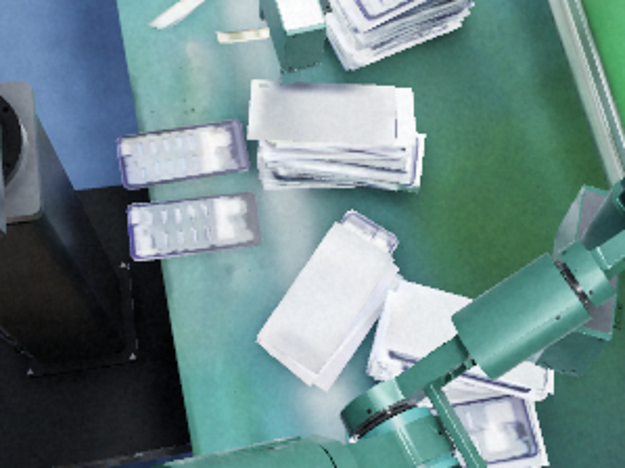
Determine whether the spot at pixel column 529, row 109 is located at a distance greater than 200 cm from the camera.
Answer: no
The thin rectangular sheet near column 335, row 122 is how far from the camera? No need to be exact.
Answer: That's 110 cm.
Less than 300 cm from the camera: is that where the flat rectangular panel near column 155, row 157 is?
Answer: yes
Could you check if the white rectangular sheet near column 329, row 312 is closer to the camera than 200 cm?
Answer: yes
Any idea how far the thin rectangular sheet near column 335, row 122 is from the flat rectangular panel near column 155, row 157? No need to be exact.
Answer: Around 25 cm, point to point.
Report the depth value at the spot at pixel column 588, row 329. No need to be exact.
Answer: The depth is 72 cm.
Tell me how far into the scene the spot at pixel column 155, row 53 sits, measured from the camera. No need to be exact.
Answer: The spot at pixel column 155, row 53 sits about 123 cm away.
